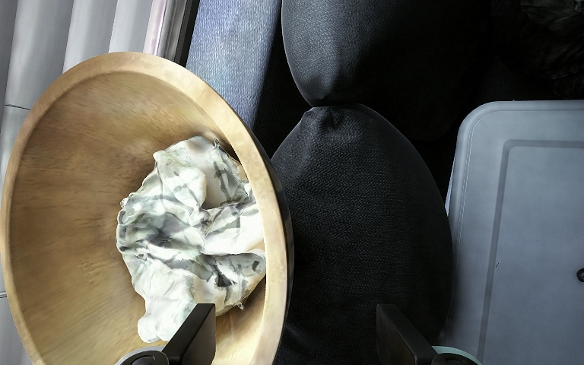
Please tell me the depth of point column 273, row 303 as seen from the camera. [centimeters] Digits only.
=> 17.5
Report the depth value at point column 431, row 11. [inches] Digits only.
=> 13.7
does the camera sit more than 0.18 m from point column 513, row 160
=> Yes
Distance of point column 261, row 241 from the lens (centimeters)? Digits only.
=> 26.8
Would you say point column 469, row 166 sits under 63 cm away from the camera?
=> Yes
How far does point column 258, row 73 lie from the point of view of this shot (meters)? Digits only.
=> 0.360
